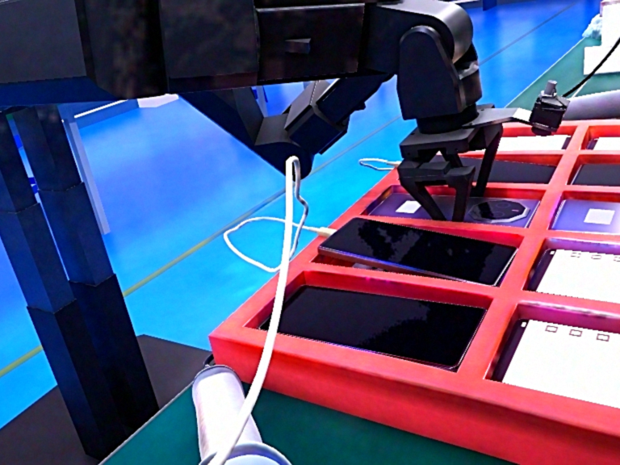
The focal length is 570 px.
Tell me the distance from the viewpoint to the white cable near (278, 307).
(A) 18.5 cm
(B) 12.1 cm
(A) 18.5 cm
Please tell me whether the surface at (385, 303) or the surface at (10, 164) is farther from the camera.
(A) the surface at (10, 164)
(B) the surface at (385, 303)
(A) the surface at (10, 164)
At what distance from the camera does the surface at (172, 303) appear?
(A) 215.0 cm
(B) 70.6 cm
(C) 123.2 cm
(D) 375.1 cm
(A) 215.0 cm
Need the farther of the surface at (180, 353) and the surface at (22, 63) from the camera.
(A) the surface at (22, 63)
(B) the surface at (180, 353)
(B) the surface at (180, 353)
